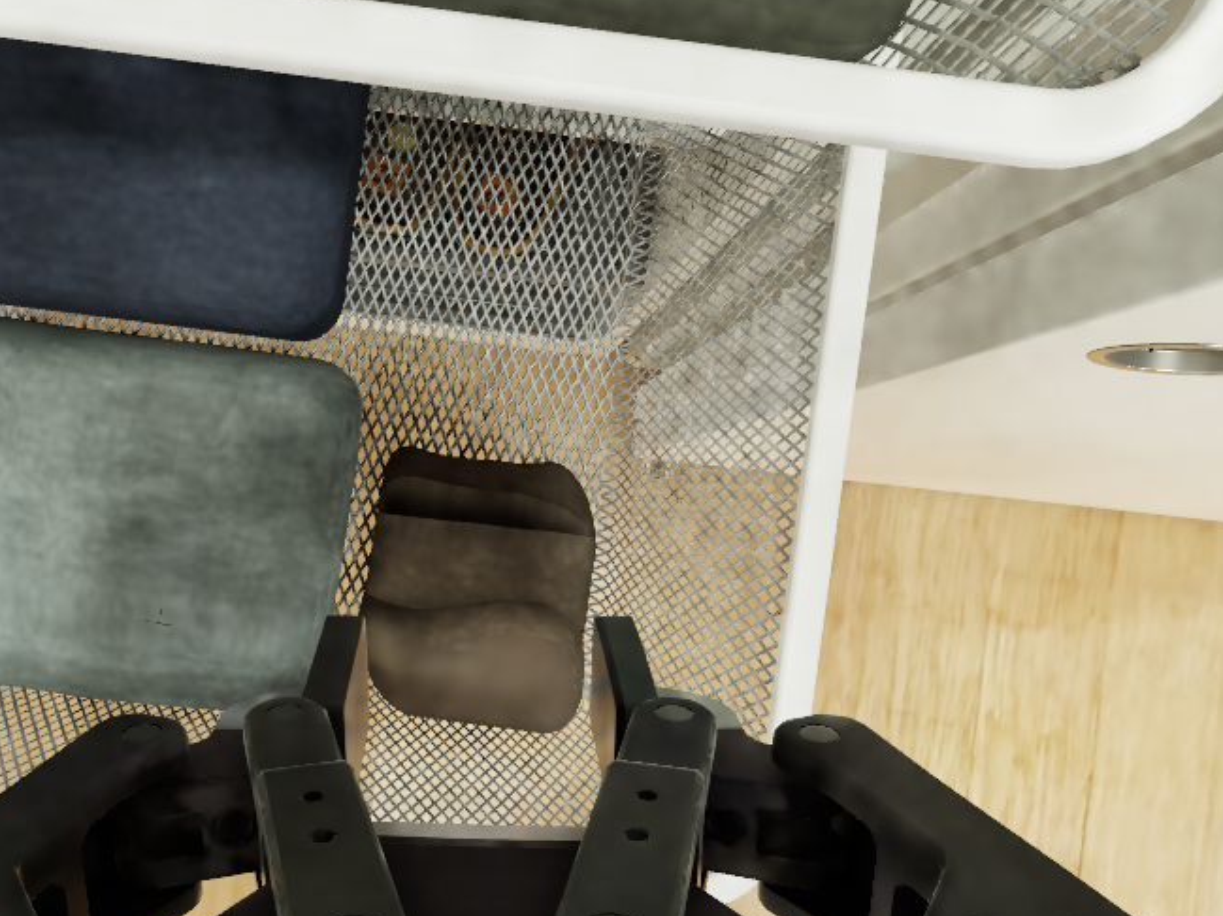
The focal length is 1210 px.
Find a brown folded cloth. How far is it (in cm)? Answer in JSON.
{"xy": [477, 534], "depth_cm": 46.7}
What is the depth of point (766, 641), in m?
1.35
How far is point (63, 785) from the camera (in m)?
0.15
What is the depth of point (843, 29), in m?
0.24
